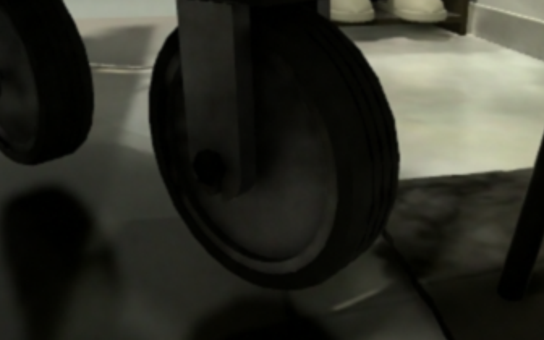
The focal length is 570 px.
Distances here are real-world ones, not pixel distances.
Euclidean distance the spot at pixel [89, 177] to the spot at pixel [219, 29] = 13.6 inches
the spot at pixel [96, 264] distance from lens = 17.4 inches
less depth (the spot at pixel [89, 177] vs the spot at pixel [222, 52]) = the spot at pixel [222, 52]
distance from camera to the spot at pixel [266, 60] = 12.2 inches
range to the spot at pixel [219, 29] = 11.5 inches
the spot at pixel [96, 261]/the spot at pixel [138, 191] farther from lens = the spot at pixel [138, 191]
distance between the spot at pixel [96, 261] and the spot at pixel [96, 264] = 0.2 inches
